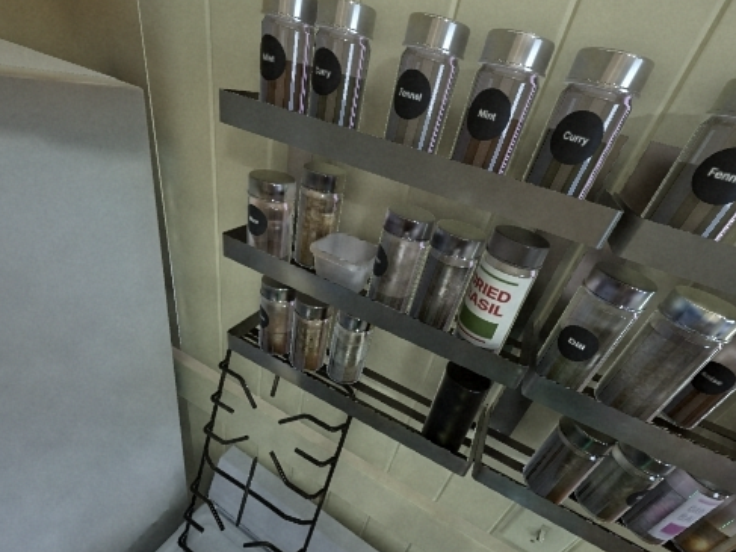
<question>nearer the camera? pixel [230, 262] or pixel [395, 100]</question>
<answer>pixel [395, 100]</answer>
<question>What's the camera depth reading for the spice jar @ [434, 55]? Answer in millimetres.</question>
<answer>about 228 mm</answer>
<question>Out of pixel [351, 170] and pixel [532, 9], which one is the farther away?</question>
<answer>pixel [351, 170]</answer>
